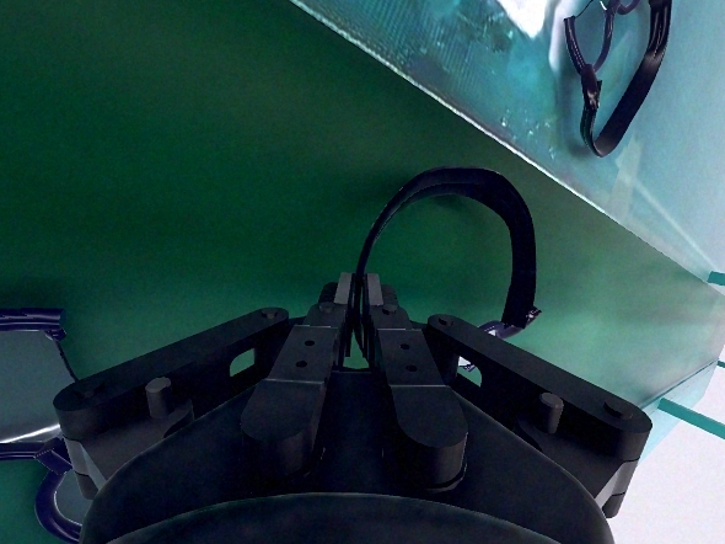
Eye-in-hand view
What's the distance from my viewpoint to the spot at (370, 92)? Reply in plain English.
The depth of the spot at (370, 92) is 17.9 centimeters.
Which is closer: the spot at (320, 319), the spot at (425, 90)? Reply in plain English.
Out of the spot at (320, 319) and the spot at (425, 90), closest to the camera is the spot at (320, 319).
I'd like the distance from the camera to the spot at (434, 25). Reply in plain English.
Along the camera's viewing axis, the spot at (434, 25) is 19.0 centimeters out.
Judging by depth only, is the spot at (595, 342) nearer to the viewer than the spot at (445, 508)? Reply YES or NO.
NO
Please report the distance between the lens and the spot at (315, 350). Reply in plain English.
The distance between the lens and the spot at (315, 350) is 8.2 centimeters.
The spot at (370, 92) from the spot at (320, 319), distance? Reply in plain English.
Going straight from the spot at (370, 92) to the spot at (320, 319) covers 13.2 centimeters.
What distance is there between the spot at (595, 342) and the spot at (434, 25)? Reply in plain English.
The Euclidean distance from the spot at (595, 342) to the spot at (434, 25) measures 54.6 centimeters.
